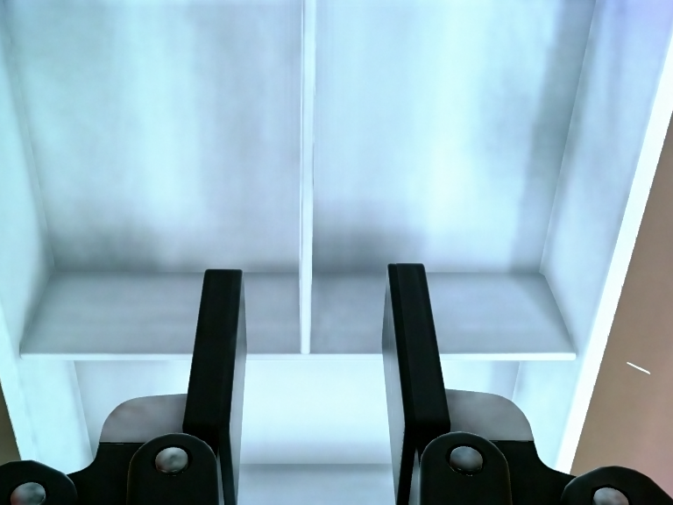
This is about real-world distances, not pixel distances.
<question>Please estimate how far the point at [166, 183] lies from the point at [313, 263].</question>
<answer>4.4 cm.</answer>
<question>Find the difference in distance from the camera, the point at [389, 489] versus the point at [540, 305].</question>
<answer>4.8 cm.</answer>
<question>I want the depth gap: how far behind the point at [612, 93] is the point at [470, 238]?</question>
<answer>4.1 cm.</answer>
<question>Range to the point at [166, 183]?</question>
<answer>21.7 cm.</answer>
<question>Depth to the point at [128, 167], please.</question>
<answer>21.4 cm.</answer>
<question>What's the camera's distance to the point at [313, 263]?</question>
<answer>23.4 cm.</answer>
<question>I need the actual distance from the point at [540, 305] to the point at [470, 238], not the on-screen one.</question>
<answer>2.4 cm.</answer>
